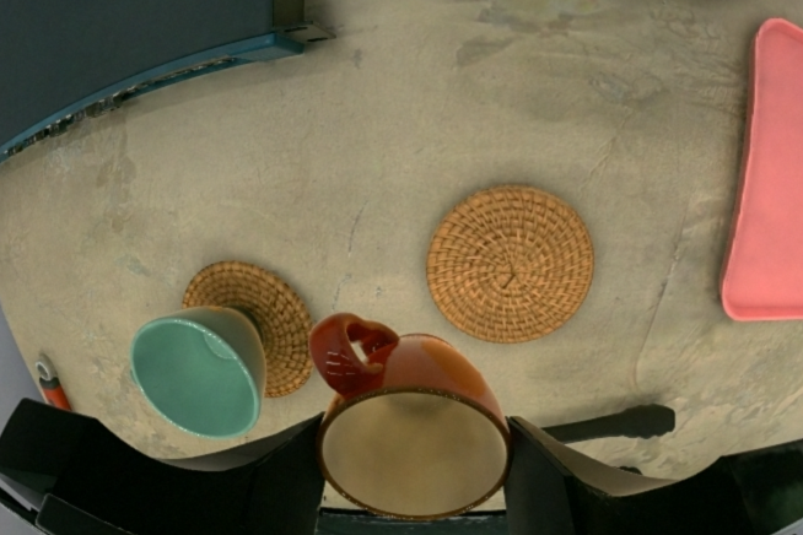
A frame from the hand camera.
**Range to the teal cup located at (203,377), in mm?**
approx. 228 millimetres

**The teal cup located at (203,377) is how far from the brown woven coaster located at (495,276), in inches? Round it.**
approx. 8 inches

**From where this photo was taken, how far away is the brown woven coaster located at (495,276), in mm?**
approx. 225 millimetres

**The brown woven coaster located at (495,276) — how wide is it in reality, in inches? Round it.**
approx. 4 inches

